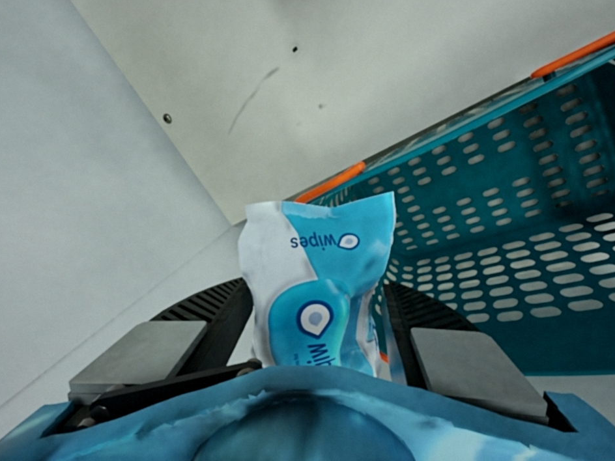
What distance along the pointing axis separates the jaws from the teal basket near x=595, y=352?
49 millimeters
Say the move that gets the fingers lined up with the teal basket.
252 millimeters right, then 81 millimeters down
